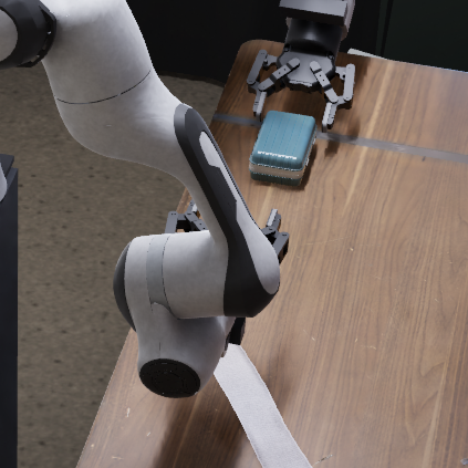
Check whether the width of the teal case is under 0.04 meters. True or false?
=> false
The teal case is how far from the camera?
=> 3.28 meters
